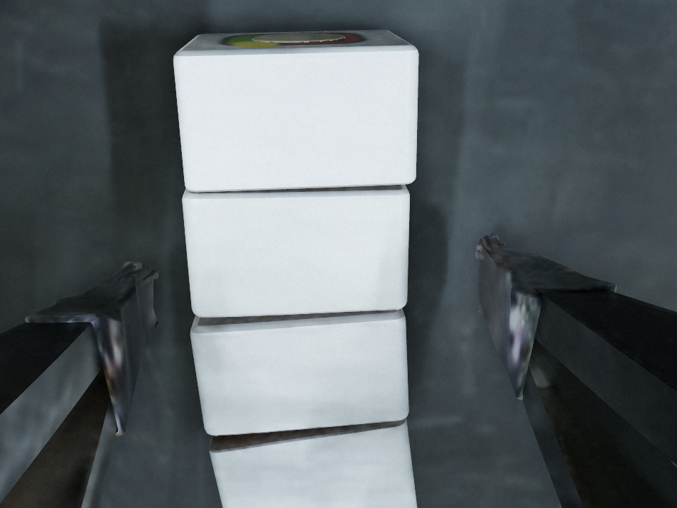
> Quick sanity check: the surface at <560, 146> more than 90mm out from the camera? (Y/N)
Y
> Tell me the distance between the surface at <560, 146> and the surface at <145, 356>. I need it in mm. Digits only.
101
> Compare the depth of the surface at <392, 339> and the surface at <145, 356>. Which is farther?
surface at <145, 356>
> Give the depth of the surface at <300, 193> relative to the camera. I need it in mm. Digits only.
122
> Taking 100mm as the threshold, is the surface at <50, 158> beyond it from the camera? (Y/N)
Y
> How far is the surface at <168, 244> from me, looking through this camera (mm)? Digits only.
161
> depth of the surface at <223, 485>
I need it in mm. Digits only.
140
